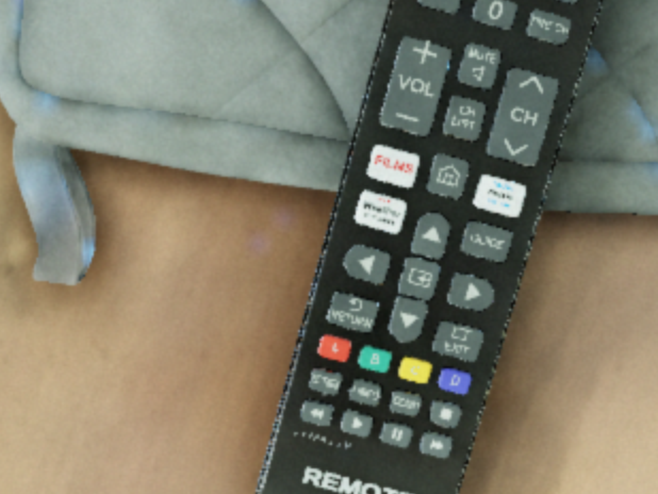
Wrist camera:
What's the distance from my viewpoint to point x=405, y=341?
Around 22 centimetres.
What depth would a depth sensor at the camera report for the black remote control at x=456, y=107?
Around 22 centimetres.
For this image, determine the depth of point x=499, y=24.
Around 22 centimetres.
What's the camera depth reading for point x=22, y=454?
Around 25 centimetres.
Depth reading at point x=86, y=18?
Around 24 centimetres.
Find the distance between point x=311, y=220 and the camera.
Around 24 centimetres.
